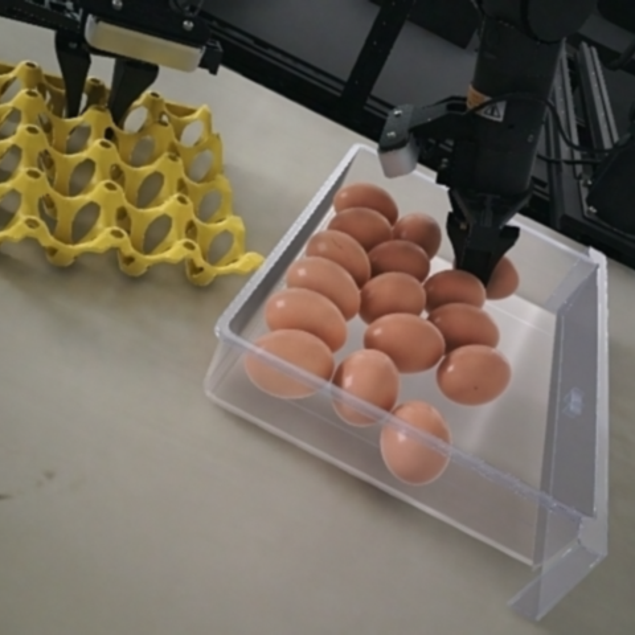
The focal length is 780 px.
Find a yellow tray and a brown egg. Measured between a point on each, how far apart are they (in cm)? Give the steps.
Yellow tray: pixel (111, 184), depth: about 51.2 cm
Brown egg: pixel (472, 365), depth: about 52.0 cm
Difference in the image plane: about 26.7 cm
Depth difference = 52.0 - 51.2 = 0.8 cm
Straight-line distance = sqrt(difference in the image plane^2 + depth difference^2) = sqrt(26.7^2 + 0.8^2) = 26.7 cm
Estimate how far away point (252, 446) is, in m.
0.46
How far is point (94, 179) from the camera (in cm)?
53.5
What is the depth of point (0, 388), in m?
0.42
